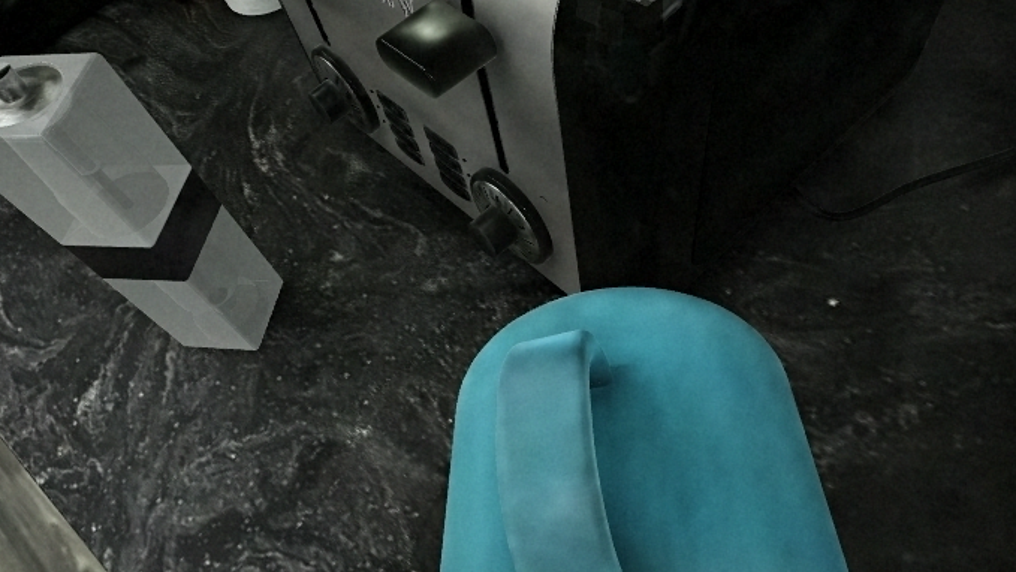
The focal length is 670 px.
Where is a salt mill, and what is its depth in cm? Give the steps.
Location: (187, 270)
Edges: (19, 98), (273, 309)
Apparent size = sqrt((273 - 19)^2 + (309 - 98)^2) = 330 px
Actual size: about 14.8 cm
Depth = focal length * actual size / apparent size = 670 * 14.8 / 330 = 30.0 cm
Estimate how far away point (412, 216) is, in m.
0.390
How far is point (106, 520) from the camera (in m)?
0.323
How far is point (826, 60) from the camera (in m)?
0.274
